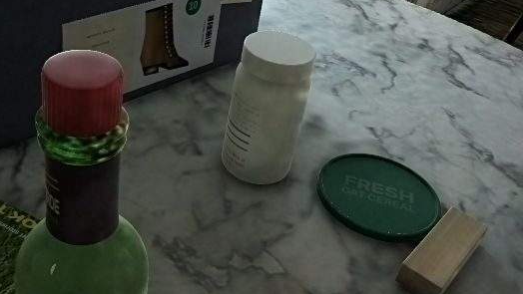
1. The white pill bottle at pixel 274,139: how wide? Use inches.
1.9 inches
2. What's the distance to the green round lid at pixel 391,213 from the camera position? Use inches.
15.7 inches
